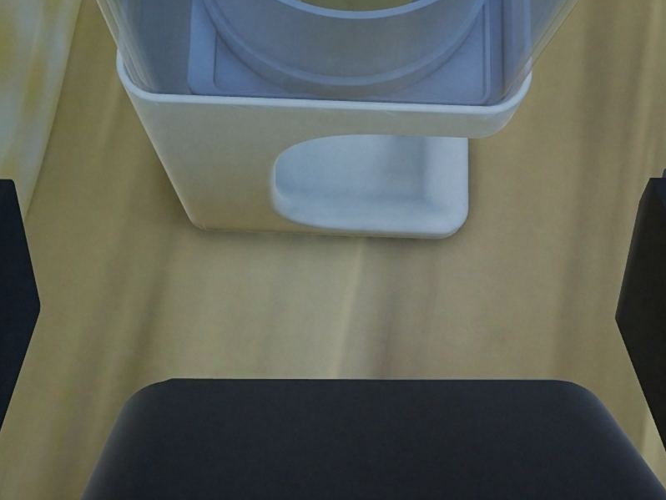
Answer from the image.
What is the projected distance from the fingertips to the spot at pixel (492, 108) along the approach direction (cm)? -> Approx. 12.5 cm.
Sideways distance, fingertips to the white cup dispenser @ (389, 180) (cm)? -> Estimate: 3.6 cm right.
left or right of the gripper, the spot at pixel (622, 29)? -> Going by the photo, right.
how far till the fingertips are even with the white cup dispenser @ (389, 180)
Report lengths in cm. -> Approximately 26.4 cm.
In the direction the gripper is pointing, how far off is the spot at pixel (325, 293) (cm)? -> It's 23.0 cm.
